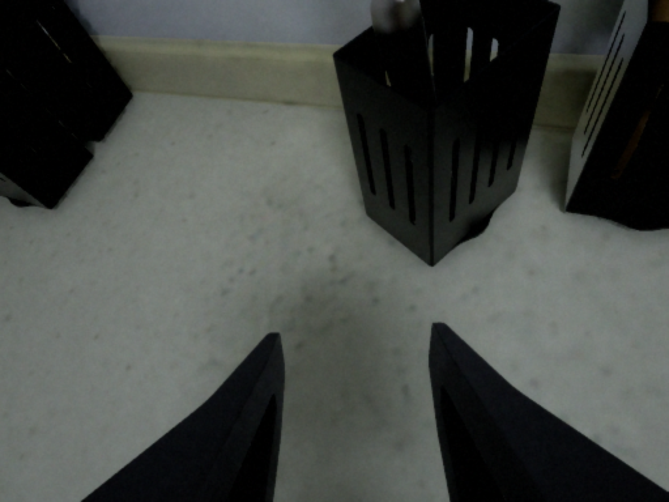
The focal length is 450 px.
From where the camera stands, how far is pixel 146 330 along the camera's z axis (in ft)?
0.996

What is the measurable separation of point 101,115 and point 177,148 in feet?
0.266

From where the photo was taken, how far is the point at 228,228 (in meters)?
0.330

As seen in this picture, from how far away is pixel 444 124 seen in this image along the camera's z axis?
0.601 feet

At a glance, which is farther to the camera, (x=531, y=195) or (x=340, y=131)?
(x=340, y=131)

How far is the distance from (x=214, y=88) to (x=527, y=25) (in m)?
0.273

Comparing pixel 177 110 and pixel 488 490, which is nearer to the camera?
pixel 488 490

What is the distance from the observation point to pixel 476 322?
25.8 cm

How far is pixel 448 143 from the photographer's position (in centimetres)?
19.5

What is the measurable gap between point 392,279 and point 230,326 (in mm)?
109

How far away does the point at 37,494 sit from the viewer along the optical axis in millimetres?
265

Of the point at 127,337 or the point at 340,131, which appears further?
the point at 340,131

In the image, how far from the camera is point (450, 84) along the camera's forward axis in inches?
10.79

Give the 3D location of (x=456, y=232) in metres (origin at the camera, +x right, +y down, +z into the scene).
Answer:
(0.073, -0.011, 0.266)

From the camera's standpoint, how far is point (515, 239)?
27.7 cm

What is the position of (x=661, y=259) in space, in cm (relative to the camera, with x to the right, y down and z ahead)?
(18.5, 0.5, 25.2)

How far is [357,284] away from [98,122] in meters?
0.285
